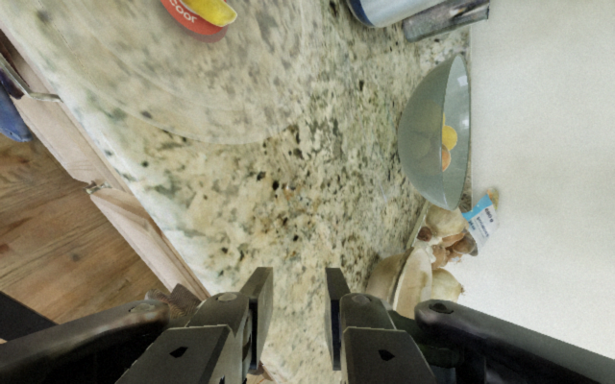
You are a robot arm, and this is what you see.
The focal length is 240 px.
The camera sees the fruit bowl at x=450, y=98 at a depth of 0.55 m.
Along the camera's viewing axis, the surface at x=413, y=53 is 0.54 m out.
Going straight from the fruit bowl at x=450, y=98 to the surface at x=413, y=53 covers 0.13 m.
